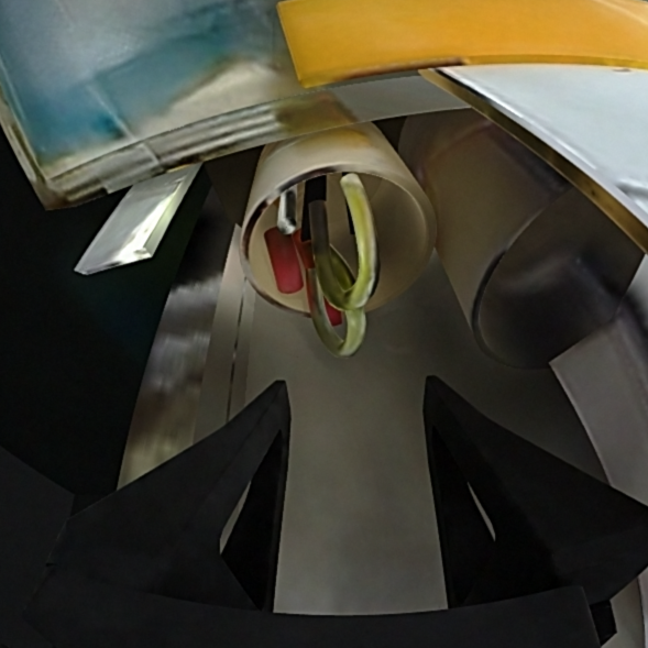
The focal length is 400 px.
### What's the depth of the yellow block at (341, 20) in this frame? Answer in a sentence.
The photo places the yellow block at (341, 20) at a depth of 10.7 cm.

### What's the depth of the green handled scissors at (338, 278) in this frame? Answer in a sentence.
The photo places the green handled scissors at (338, 278) at a depth of 15.3 cm.

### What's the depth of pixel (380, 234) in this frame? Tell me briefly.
The photo places pixel (380, 234) at a depth of 22.0 cm.

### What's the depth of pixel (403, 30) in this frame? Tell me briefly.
The photo places pixel (403, 30) at a depth of 10.3 cm.

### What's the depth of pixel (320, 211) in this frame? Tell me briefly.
The photo places pixel (320, 211) at a depth of 15.2 cm.

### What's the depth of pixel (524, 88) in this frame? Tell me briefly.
The photo places pixel (524, 88) at a depth of 7.7 cm.

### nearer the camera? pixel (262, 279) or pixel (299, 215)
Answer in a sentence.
Of pixel (299, 215) and pixel (262, 279), the one nearer the lens is pixel (262, 279).

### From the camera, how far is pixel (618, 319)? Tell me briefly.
The photo places pixel (618, 319) at a depth of 11.3 cm.

